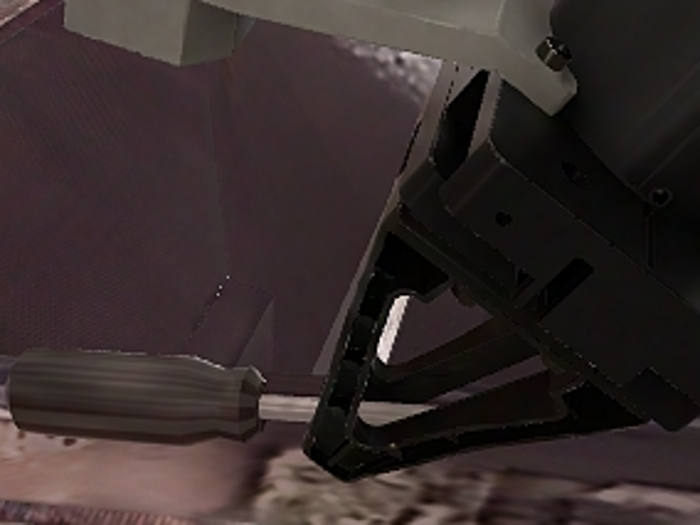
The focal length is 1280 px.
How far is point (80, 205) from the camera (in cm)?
72.0
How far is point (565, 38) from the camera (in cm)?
21.5
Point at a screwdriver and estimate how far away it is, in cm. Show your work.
Position in the image: (183, 410)
Endpoints: (158, 443), (163, 355)
Apparent span = √((163 - 158)² + (443 - 355)²) = 88 px
Real span ≈ 2.0 cm
Depth = focal length · real span / apparent span = 1280 · 2.0 / 88 = 29.1 cm
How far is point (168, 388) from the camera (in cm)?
28.7
